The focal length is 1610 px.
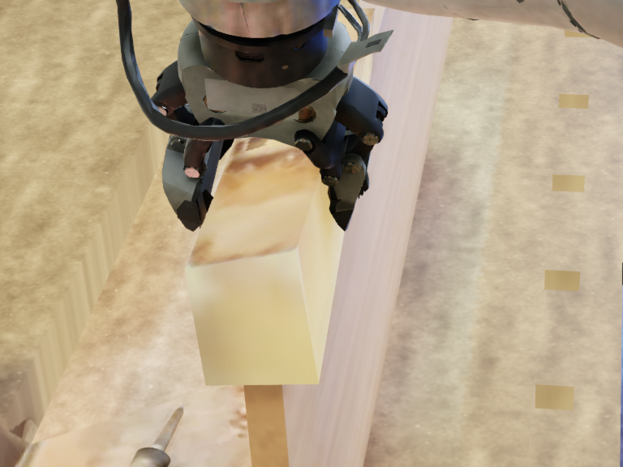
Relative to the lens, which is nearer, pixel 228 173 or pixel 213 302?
pixel 213 302

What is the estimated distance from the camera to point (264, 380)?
2.478 feet

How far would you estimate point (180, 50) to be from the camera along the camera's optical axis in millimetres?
720

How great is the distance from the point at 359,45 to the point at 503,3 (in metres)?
0.166

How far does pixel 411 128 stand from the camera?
128.2 centimetres

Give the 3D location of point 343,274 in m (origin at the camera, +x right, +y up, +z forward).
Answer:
(0.019, -0.024, 0.950)

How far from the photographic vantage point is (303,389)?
0.829 meters

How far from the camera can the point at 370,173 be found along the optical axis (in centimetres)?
104.8

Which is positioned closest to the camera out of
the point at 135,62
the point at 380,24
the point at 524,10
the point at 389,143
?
the point at 524,10

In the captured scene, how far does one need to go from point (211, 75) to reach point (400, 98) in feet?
1.625

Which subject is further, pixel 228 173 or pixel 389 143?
pixel 389 143

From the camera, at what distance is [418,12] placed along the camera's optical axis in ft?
1.726

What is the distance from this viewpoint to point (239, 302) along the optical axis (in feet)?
2.399

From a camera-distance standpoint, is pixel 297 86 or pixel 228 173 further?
pixel 228 173

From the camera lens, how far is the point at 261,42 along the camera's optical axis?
0.673m

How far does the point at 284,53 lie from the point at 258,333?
135mm

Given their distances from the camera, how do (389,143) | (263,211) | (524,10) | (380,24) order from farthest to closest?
(389,143) > (380,24) > (263,211) > (524,10)

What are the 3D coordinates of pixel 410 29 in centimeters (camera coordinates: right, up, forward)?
(7.6, 15.7, 123.9)

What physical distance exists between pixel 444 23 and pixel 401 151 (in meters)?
0.340

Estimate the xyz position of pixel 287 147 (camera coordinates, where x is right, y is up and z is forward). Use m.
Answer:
(-0.012, 0.043, 0.815)

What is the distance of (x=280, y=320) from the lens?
2.412 feet

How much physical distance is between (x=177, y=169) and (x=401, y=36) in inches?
17.80

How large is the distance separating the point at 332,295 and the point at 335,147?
0.091 metres
